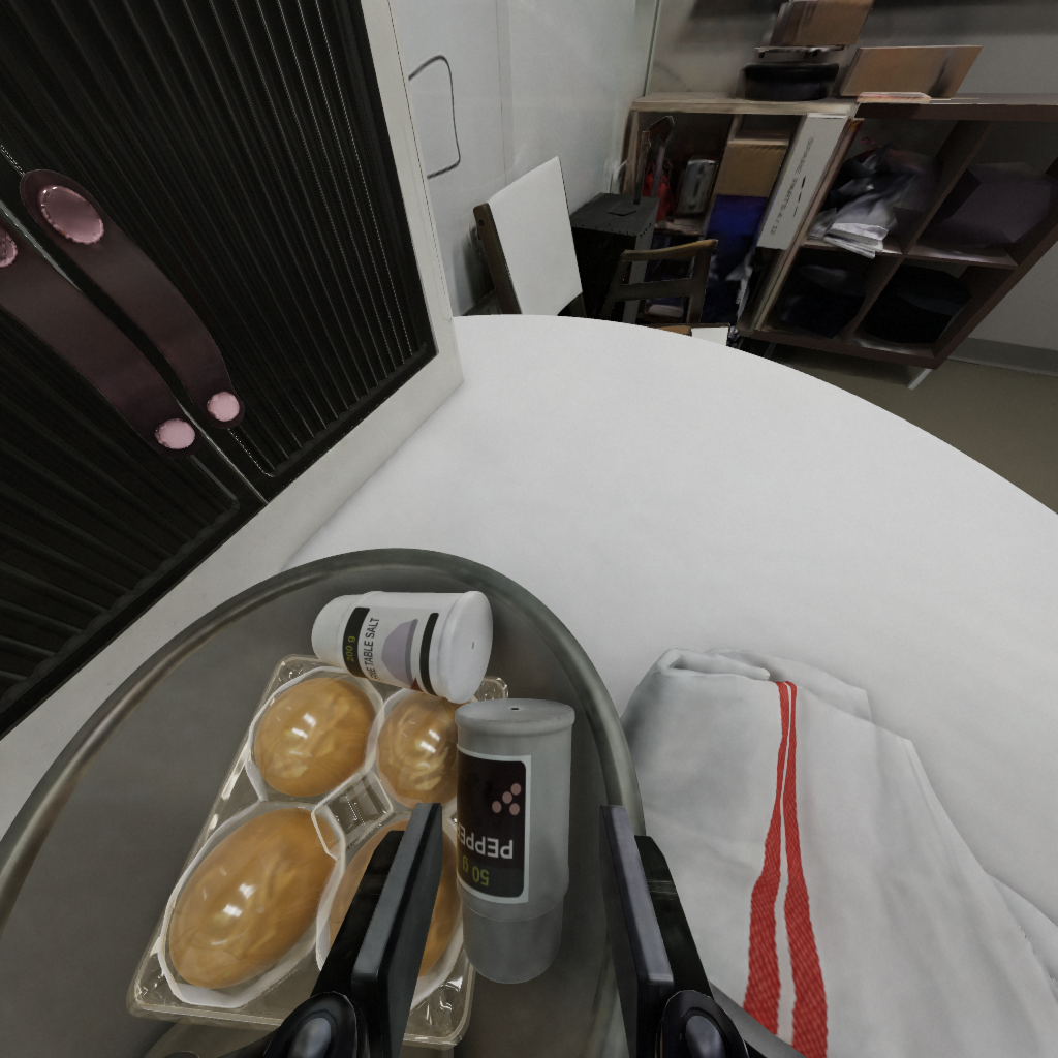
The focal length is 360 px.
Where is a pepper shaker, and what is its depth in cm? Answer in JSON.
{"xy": [523, 922], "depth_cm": 10.3}
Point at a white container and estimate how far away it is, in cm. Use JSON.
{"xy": [408, 656], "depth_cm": 13.3}
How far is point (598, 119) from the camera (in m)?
1.145
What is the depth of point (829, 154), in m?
1.152
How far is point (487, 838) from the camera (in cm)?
10.8
